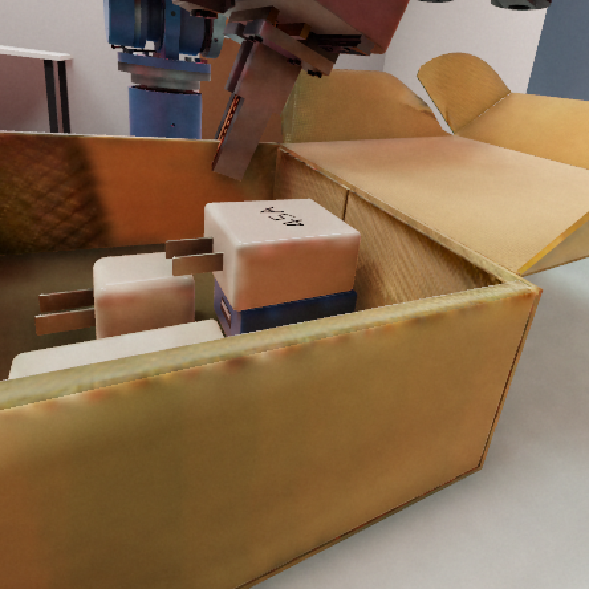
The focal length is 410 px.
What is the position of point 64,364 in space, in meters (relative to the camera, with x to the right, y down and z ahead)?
(-0.053, 0.014, 0.110)

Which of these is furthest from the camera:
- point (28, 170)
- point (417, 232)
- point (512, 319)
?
point (28, 170)

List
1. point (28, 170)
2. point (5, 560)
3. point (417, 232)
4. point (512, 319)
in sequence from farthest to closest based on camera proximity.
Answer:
1. point (28, 170)
2. point (417, 232)
3. point (512, 319)
4. point (5, 560)

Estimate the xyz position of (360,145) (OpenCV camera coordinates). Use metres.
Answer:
(0.038, -0.086, 0.220)

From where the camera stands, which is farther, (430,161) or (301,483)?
(430,161)

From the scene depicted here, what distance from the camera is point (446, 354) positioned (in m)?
0.085

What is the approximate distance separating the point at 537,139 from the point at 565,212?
0.390 ft

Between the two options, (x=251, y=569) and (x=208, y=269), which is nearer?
(x=251, y=569)

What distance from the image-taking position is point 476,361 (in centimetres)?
9.1

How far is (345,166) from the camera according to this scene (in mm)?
178

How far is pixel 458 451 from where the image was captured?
4.21 inches

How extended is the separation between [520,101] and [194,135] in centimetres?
48.1

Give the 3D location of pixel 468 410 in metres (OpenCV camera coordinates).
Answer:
(0.042, 0.026, 0.100)

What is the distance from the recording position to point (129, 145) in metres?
0.191

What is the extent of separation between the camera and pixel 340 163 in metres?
0.182

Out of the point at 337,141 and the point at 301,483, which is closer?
the point at 301,483

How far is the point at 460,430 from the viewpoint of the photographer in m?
0.102

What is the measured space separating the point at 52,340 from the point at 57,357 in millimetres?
46

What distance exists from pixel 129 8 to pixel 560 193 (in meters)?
0.559

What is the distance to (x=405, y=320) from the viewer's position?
0.075m

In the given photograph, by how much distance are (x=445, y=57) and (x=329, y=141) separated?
112mm

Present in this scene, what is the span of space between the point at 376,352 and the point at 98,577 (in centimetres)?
5.2

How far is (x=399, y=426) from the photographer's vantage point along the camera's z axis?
0.090m
